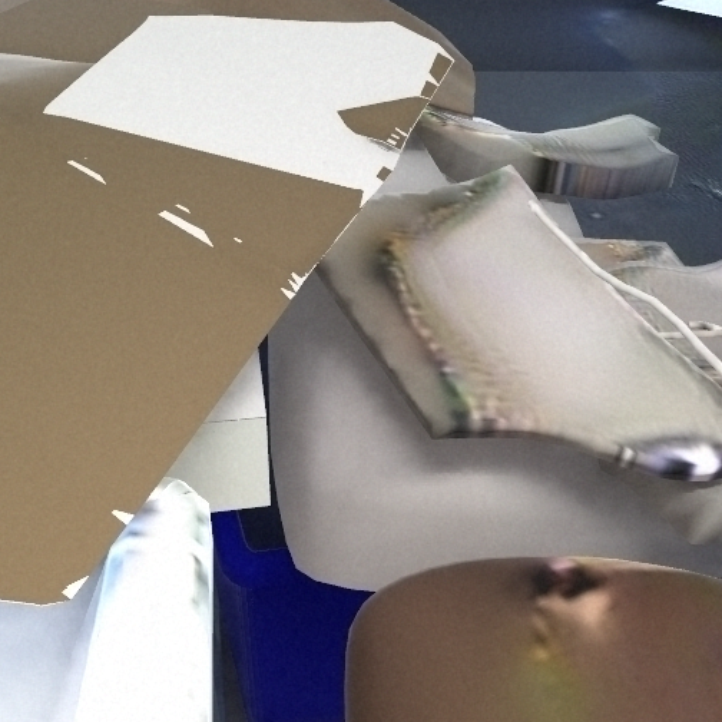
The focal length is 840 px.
distance from camera to point (275, 76): 30 centimeters
straight-line distance point (50, 155) to point (479, 451): 30 centimeters
depth at point (479, 451): 48 centimeters
camera depth of point (50, 155): 24 centimeters
point (136, 565)-point (368, 431) closer to camera: Point (136, 565)
